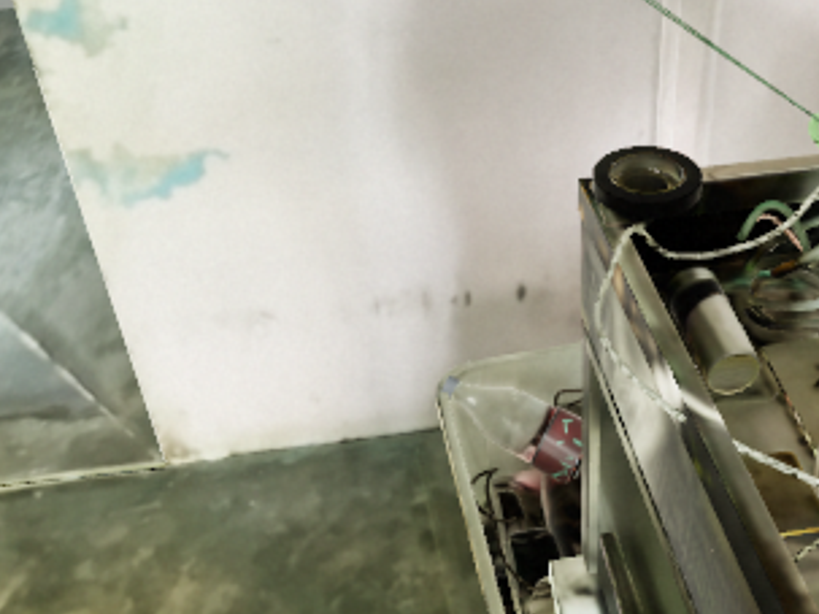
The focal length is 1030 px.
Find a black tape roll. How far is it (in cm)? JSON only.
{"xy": [641, 206], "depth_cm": 66.2}
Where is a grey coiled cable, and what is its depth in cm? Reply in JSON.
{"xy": [771, 290], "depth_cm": 72.3}
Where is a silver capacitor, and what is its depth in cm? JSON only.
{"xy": [728, 344], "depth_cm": 65.0}
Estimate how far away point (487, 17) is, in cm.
142.0
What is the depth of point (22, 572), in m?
1.629
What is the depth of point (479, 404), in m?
1.457
